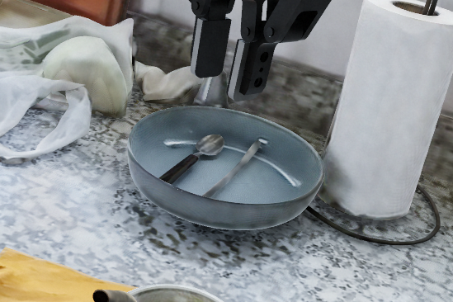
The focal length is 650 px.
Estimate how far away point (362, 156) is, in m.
0.59
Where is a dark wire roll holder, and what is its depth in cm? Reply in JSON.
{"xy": [428, 196], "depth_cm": 68.0}
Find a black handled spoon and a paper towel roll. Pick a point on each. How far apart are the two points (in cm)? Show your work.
Black handled spoon: pixel (173, 174), depth ~ 59.5 cm
Paper towel roll: pixel (388, 100), depth ~ 56.1 cm
Gap across the image ~ 19.8 cm
Depth gap = 59.5 - 56.1 = 3.4 cm
Distance = sqrt(gap across the image**2 + depth gap**2) = sqrt(19.8**2 + 3.4**2) = 20.1 cm
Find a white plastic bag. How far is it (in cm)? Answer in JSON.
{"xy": [87, 84], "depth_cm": 71.2}
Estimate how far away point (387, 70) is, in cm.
55.2
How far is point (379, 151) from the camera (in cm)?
58.3
